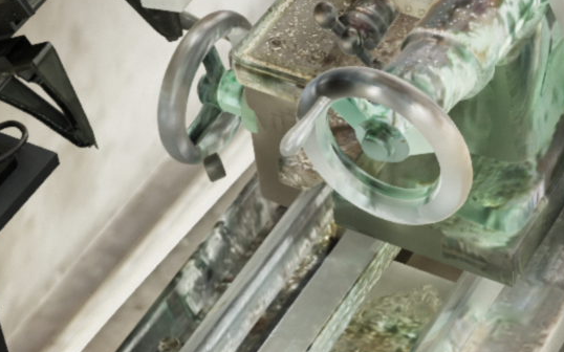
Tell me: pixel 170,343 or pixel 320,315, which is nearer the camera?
Pretty sure it's pixel 320,315.
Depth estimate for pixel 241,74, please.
Pixel 241,74 sits about 1.5 m away.
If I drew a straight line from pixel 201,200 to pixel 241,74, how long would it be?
They're about 1.3 m apart.
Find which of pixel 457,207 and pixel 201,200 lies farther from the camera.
The farther one is pixel 201,200.
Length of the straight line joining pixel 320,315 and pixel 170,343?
I get 0.3 m.
